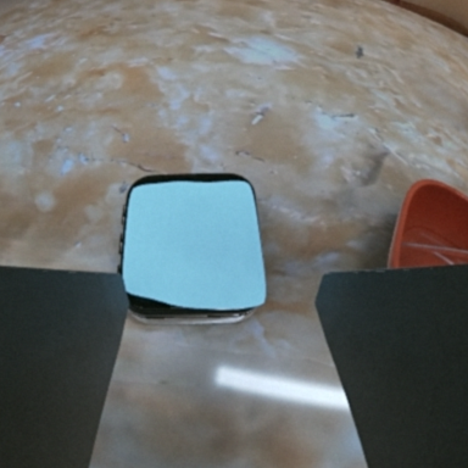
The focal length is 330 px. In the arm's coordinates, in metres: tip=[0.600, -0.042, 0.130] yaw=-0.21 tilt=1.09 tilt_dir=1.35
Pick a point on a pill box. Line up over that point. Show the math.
Pill box: at (207, 260)
Spot straight below the gripper: (214, 335)
Error right in the image: about -0.003 m
Error up in the image: about 0.029 m
Image right, in the arm's axes = (cos(yaw), sin(yaw)) = (cos(-0.21), sin(-0.21)) = (0.978, -0.208)
Image up, in the arm's axes = (-sin(yaw), cos(yaw)) = (0.208, 0.978)
Move = error right * image right + error up * image up = -0.003 * (0.978, -0.208) + 0.029 * (0.208, 0.978) = (0.003, 0.029) m
Goal = tip + move = (0.600, -0.042) + (0.003, 0.029) = (0.603, -0.013) m
Length of the move = sqrt(0.003^2 + 0.029^2) = 0.029 m
Lined up to begin with (within 0.02 m)? 0.029 >= 0.02, so no
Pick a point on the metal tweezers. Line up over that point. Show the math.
Metal tweezers: at (443, 250)
Spot straight below the gripper: (214, 335)
Error right in the image: about 0.122 m
Error up in the image: about 0.033 m
Image right, in the arm's axes = (cos(yaw), sin(yaw)) = (cos(-0.21), sin(-0.21)) = (0.978, -0.208)
Image up, in the arm's axes = (-sin(yaw), cos(yaw)) = (0.208, 0.978)
Move = error right * image right + error up * image up = 0.122 * (0.978, -0.208) + 0.033 * (0.208, 0.978) = (0.126, 0.007) m
Goal = tip + move = (0.600, -0.042) + (0.126, 0.007) = (0.726, -0.035) m
Length of the move = sqrt(0.126^2 + 0.007^2) = 0.126 m
Lined up to begin with (within 0.02 m)? 0.126 >= 0.02, so no
